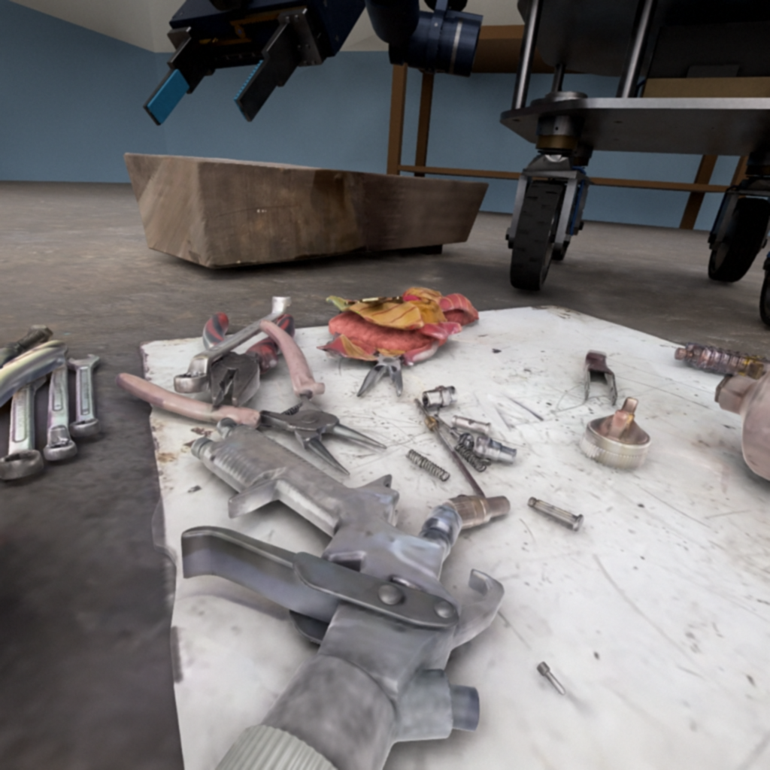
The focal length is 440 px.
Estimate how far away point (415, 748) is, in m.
0.125
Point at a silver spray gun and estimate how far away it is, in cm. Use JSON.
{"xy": [396, 627], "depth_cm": 13.0}
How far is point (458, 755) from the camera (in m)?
0.124
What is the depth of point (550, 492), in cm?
23.6
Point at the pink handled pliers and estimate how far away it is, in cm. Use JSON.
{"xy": [307, 425], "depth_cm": 26.2}
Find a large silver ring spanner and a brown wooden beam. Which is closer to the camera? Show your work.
Large silver ring spanner: at (187, 384), depth ≈ 27.7 cm
Brown wooden beam: at (179, 215), depth ≈ 63.6 cm
Compare the depths: 27.7 < 63.6
Closer: large silver ring spanner
